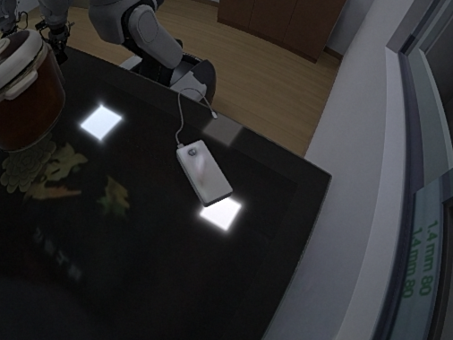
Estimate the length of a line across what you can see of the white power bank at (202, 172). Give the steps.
Real size ≈ 7.1 cm
Edge pixels: (189, 180), (217, 165)
Apparent size = √((217 − 189)² + (180 − 165)²) = 32 px
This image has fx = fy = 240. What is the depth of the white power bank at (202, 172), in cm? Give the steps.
Distance from the camera = focal length × real size ÷ apparent size = 240 × 7.1 ÷ 32 = 53.2 cm
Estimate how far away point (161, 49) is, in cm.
95.4
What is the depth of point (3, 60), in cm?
28.9
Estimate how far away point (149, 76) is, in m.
1.20
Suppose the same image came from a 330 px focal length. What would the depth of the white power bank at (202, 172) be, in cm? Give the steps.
Distance from the camera = focal length × real size ÷ apparent size = 330 × 7.1 ÷ 32 = 73.2 cm
